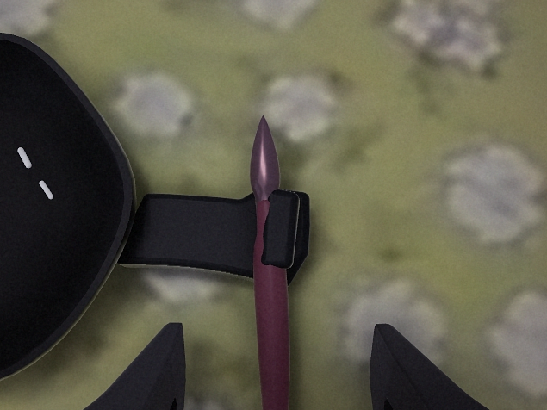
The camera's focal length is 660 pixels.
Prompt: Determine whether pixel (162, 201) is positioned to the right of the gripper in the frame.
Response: No.

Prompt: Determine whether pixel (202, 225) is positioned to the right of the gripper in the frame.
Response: No.

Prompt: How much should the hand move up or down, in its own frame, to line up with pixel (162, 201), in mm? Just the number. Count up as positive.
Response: +22

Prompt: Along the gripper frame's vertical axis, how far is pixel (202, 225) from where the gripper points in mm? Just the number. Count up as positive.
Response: +18

